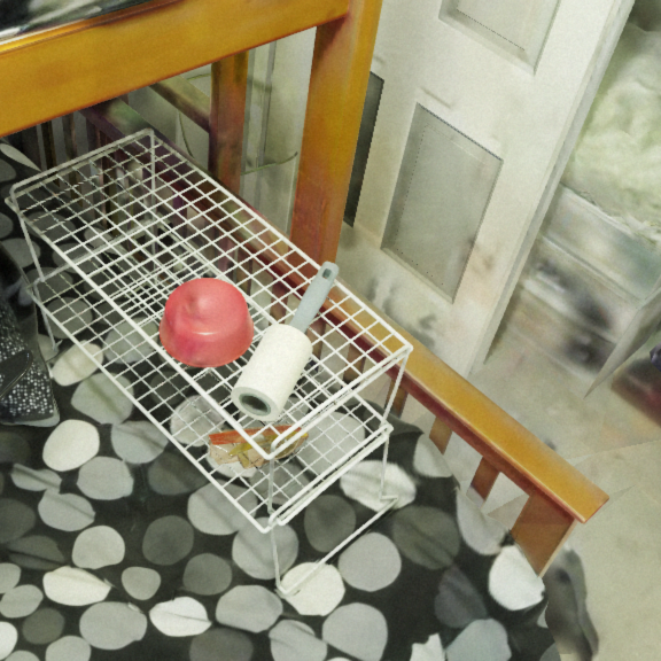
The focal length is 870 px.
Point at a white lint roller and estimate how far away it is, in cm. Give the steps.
Location: (281, 359)
Opposite edges: (268, 327), (311, 350)
Span in the image = √((311 - 268)² + (350 - 327)²) = 49 px
True span ≈ 5.9 cm
Distance = focal length × true span / span in the image = 870 × 5.9 / 49 = 104.8 cm
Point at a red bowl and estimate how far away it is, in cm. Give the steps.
Location: (200, 339)
Opposite edges: (159, 323), (253, 323)
Span in the image = 253 - 159 = 94 px
True span ≈ 11.5 cm
Distance = focal length × true span / span in the image = 870 × 11.5 / 94 = 106.4 cm
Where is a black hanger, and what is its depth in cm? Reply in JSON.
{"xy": [16, 372], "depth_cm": 103.3}
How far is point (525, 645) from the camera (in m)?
1.429
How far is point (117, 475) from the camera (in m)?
1.341
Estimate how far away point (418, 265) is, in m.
2.505
